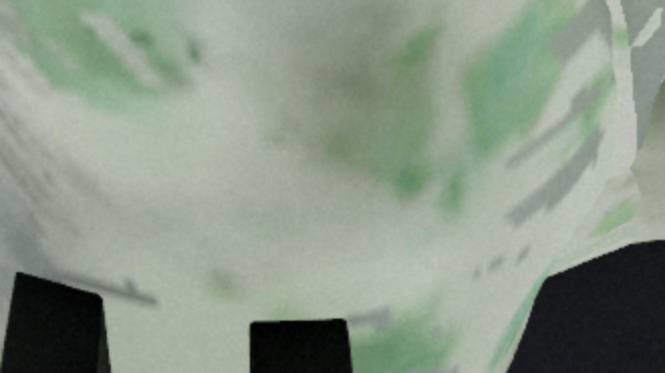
Prompt: Depth of the surface at 629,214 from the viewer? (Unit: metres)
Response: 0.135

Prompt: How far is the surface at 194,333 from me, looking through this camera? (Unit: metres)
Response: 0.084

Prompt: What is the direct line distance between the surface at 194,333 and the surface at 53,291? (Unit: metres)
Response: 0.012

Prompt: How far away from the viewer does the surface at 234,160 sit? (Unit: metres)
Response: 0.072

